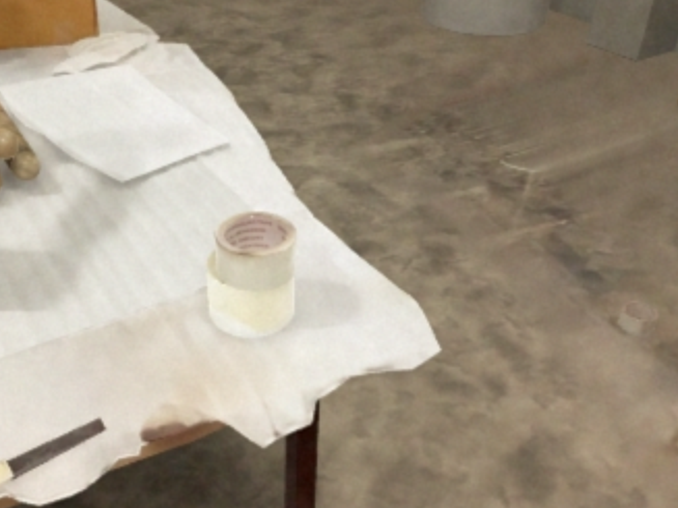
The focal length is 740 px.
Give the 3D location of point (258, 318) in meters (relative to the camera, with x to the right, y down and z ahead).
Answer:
(-0.096, 0.074, 0.854)

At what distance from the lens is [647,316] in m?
2.052

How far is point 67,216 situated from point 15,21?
2.565 ft

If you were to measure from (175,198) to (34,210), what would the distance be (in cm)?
21.1

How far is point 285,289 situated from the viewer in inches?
33.70

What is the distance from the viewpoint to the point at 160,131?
50.65 inches

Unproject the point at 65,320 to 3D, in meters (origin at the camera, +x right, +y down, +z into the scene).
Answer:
(-0.333, 0.080, 0.874)

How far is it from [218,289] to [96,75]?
85.3cm

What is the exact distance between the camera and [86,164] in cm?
119.3

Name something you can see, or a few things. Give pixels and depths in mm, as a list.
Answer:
- white foam sheet [127,144]: 1239 mm
- flat grey utensil [44,455]: 708 mm

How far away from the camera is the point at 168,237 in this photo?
1030mm

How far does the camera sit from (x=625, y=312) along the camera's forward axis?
201.5 centimetres

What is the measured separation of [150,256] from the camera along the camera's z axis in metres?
0.991

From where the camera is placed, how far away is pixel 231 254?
80.3 cm
